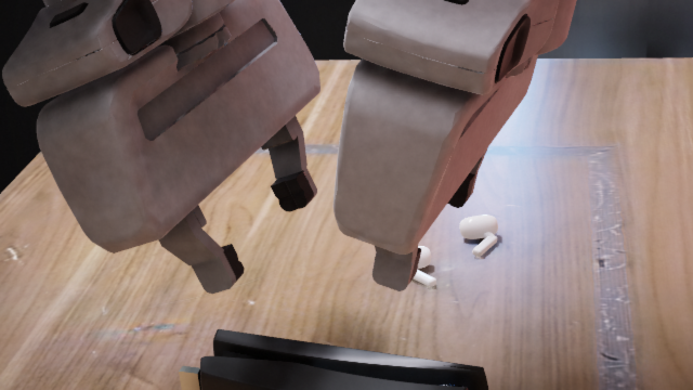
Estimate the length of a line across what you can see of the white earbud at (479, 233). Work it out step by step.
Actual span ≈ 2.2 cm
Endpoints: (469, 239), (496, 223)
Span in the image = √((496 − 469)² + (239 − 223)²) = 31 px
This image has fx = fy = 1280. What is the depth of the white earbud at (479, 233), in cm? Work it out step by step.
Depth = focal length × actual span / span in the image = 1280 × 2.2 / 31 = 90.8 cm
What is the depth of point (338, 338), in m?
0.772
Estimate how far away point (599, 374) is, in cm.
71.8
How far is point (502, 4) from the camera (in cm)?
52.0
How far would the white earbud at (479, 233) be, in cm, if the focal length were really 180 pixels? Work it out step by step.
Depth = focal length × actual span / span in the image = 180 × 2.2 / 31 = 12.8 cm
